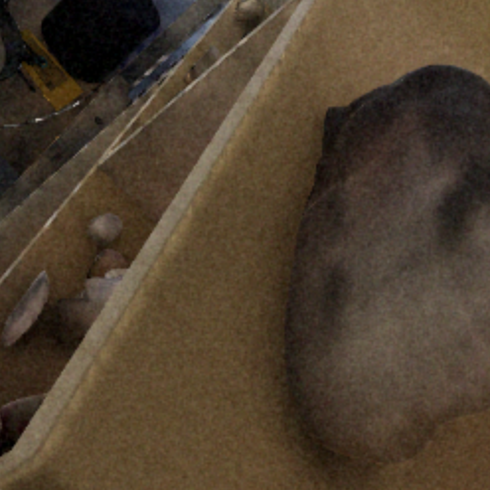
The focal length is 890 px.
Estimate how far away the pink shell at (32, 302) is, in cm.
50.4
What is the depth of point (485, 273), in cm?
18.6
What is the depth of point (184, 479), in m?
0.189
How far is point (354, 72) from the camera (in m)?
0.352
